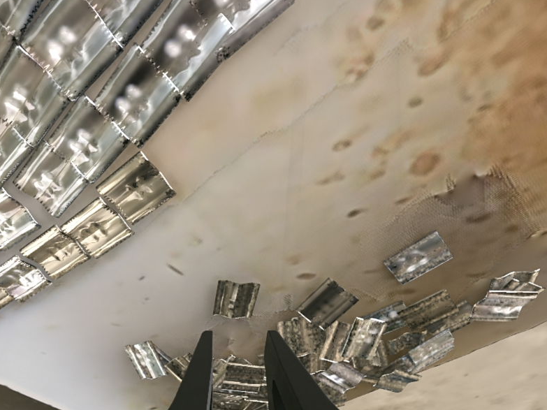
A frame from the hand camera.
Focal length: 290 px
In the comparison between the metal clip located at (x=438, y=310) and pixel (x=125, y=101), the closer to the camera is pixel (x=125, y=101).
In the comparison between pixel (x=245, y=383) and pixel (x=518, y=26), the closer to the camera is pixel (x=518, y=26).
In the comparison between pixel (x=119, y=75) and pixel (x=497, y=105), the closer to the camera is pixel (x=119, y=75).
